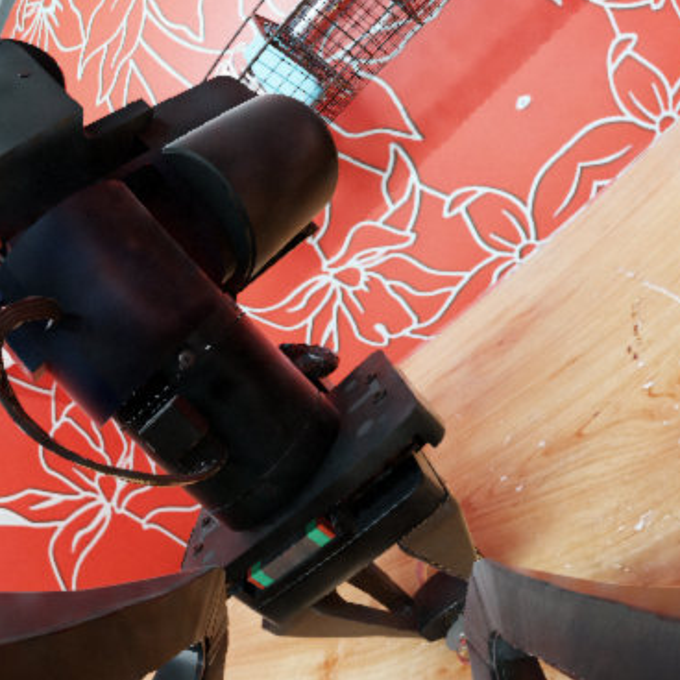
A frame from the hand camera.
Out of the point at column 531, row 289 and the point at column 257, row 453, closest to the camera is the point at column 257, row 453.
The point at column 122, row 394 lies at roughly 11.3 cm from the camera.
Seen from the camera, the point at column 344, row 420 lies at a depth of 14.8 cm.
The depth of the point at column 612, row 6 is 36.0 cm.
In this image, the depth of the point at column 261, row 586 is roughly 12.7 cm.
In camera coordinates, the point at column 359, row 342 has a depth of 63.0 cm.
